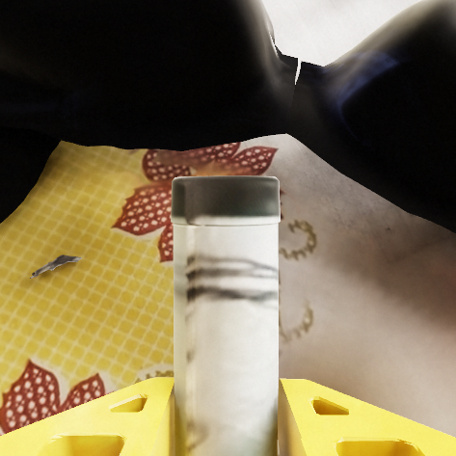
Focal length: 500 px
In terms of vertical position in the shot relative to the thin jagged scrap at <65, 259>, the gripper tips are further down.
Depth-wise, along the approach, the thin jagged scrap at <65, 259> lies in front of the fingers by 9.4 cm.
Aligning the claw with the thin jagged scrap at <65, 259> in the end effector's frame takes 6.1 cm to the left and 3.0 cm down.
